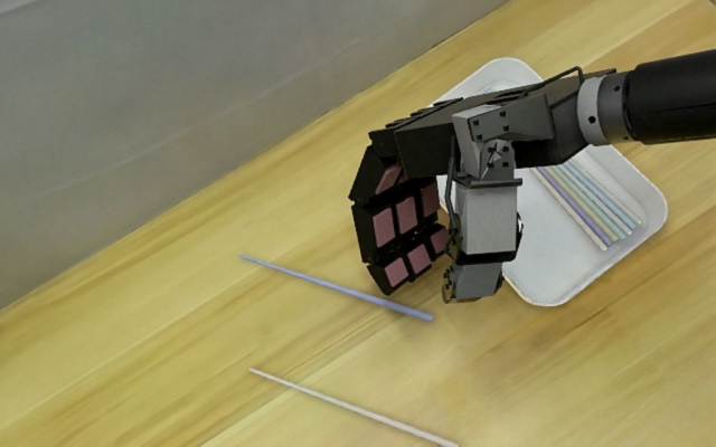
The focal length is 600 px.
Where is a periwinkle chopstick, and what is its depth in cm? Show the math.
Location: (330, 285)
Endpoints: (239, 254), (432, 319)
Span in pixels = √((432 - 239)² + (319 - 254)²) = 204 px
Real span ≈ 24.8 cm
Distance = focal length · real span / span in pixels = 600 · 24.8 / 204 = 72.9 cm
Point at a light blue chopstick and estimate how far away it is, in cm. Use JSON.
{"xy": [630, 224], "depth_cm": 69.3}
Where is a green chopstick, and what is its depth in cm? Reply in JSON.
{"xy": [620, 232], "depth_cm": 69.1}
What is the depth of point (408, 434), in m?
0.66
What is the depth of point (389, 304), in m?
0.70
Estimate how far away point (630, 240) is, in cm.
69.4
